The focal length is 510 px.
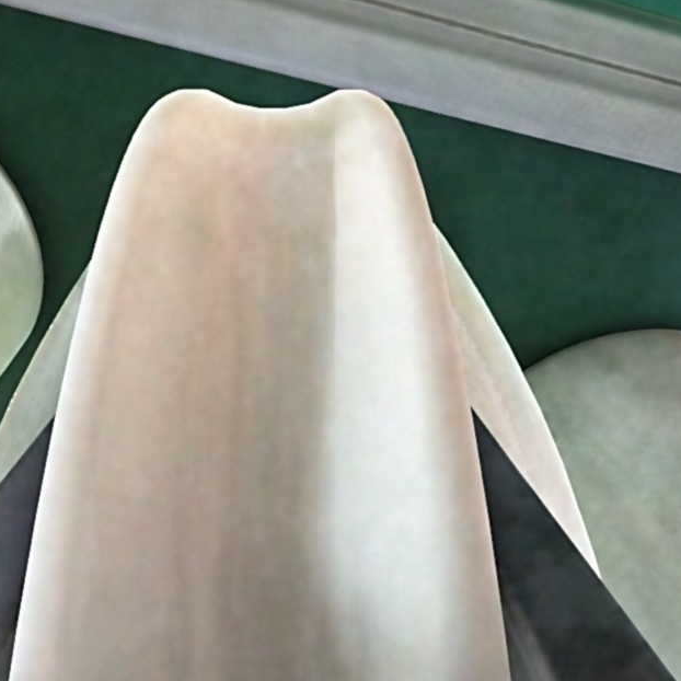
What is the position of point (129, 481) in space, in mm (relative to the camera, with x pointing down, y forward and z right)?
(7, 26, -12)

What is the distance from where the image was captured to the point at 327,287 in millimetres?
35

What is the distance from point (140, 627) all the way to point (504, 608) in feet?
0.07

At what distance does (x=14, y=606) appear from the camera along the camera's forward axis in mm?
27

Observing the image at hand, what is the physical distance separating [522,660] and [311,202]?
1.25 inches

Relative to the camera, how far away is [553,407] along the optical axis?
0.761ft

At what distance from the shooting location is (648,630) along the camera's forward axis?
0.17 metres

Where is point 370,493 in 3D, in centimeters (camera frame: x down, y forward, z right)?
(0.8, 2.9, 0.1)

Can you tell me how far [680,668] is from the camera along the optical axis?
0.541ft

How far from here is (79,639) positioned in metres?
0.02

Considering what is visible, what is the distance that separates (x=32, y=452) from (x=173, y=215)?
2.2cm

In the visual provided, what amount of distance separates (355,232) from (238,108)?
0.03 metres

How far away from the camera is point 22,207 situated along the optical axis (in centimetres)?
17.8

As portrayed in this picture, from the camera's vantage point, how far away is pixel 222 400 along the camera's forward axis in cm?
3.1

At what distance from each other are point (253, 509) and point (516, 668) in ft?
0.05

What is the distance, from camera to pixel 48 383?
0.297 ft

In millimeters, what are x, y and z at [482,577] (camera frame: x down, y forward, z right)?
(11, 27, 6)

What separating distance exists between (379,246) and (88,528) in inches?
0.94
